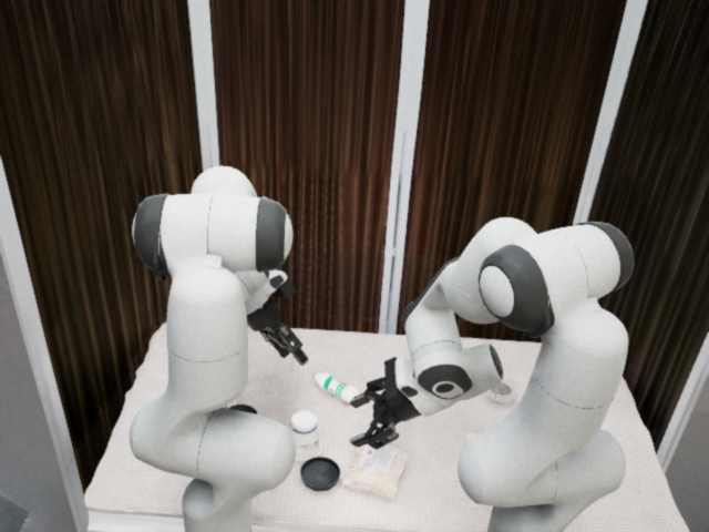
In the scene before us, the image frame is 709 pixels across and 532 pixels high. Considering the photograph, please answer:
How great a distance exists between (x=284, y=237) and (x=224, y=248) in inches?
3.21

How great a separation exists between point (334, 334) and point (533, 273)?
1061 millimetres

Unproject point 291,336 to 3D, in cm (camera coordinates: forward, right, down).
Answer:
(146.7, -13.0, 14.6)

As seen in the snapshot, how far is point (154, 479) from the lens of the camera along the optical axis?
1.430 metres

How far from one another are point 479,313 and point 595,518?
2.082 ft

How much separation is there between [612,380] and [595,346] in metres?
0.060

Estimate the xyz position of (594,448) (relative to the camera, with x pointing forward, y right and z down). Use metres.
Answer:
(1.041, 0.354, 0.269)

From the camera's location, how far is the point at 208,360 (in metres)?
0.933

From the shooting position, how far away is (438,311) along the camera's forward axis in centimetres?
127.5

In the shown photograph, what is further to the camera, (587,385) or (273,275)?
(273,275)

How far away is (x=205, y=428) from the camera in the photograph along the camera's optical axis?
1034 mm

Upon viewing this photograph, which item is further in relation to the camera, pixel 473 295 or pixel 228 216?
pixel 473 295

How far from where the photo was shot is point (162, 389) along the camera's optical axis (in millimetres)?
1653

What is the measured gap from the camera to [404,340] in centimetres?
186.5

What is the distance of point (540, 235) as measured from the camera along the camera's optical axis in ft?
3.005

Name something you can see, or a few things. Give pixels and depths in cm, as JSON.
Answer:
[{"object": "black round tray", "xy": [321, 479], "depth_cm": 144.5}]

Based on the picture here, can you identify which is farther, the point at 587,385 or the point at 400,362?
the point at 400,362

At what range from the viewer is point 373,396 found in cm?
142.6
